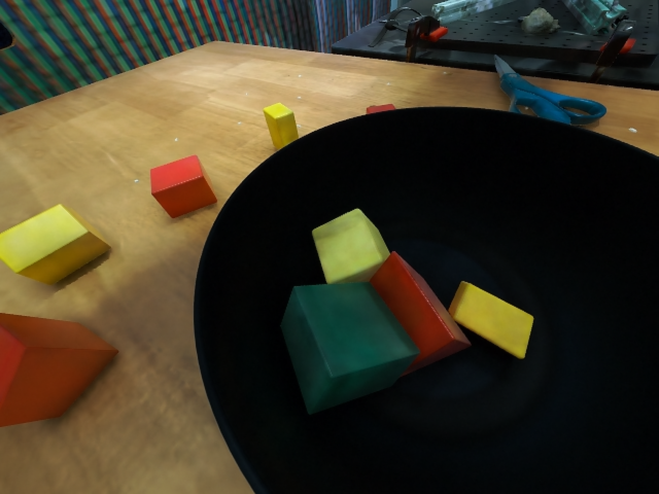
From the viewpoint of this photo, the green block at (366, 347) is 8.4 centimetres away.
Relative to the camera, the spot at pixel (531, 452) sits at a depth of 8.3 centimetres.
A string stretched from the pale yellow block at (359, 246) to the red block at (420, 302) would measure 3.7 centimetres.
